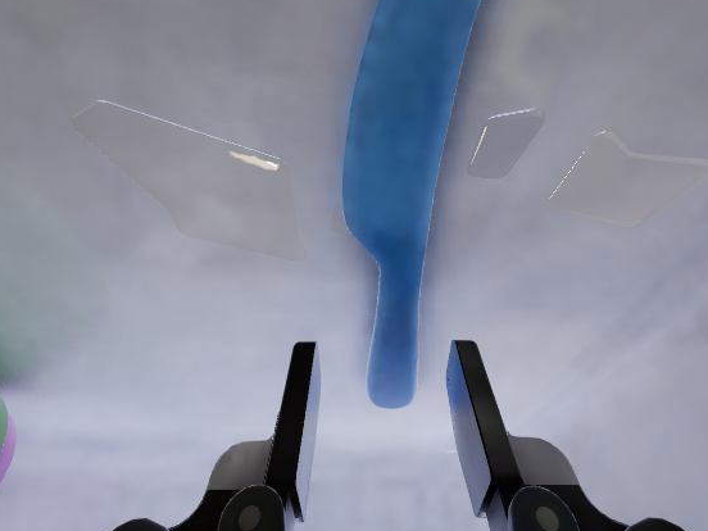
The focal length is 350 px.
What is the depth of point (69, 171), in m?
0.09
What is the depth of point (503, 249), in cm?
10.5
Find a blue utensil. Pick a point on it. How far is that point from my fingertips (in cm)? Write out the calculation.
Where the fingertips would meet: at (384, 356), depth ≈ 11.1 cm
Blue utensil: at (422, 39), depth ≈ 6.2 cm
Forward = object depth - fingertip depth = 6.2 - 11.1 = -4.9 cm
Right of the fingertips ≈ 0.4 cm
Down from the fingertips ≈ -7.4 cm
Distance = sqrt(forward^2 + right^2 + down^2) = sqrt((-4.9)^2 + 0.4^2 + (-7.4)^2) = 8.9 cm
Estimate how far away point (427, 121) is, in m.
0.07
